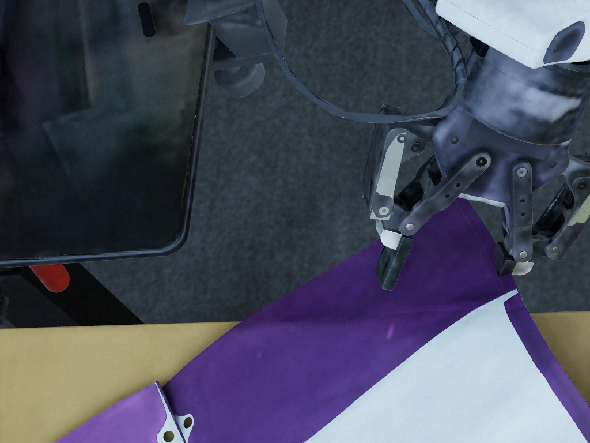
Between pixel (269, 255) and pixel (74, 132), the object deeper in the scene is pixel (269, 255).
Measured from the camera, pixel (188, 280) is 2.08 m away.
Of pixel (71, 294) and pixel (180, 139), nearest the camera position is pixel (180, 139).
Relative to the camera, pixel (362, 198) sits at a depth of 2.05 m.
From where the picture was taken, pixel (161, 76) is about 1.28 m away.
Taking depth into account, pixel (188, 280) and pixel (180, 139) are 0.84 m apart.
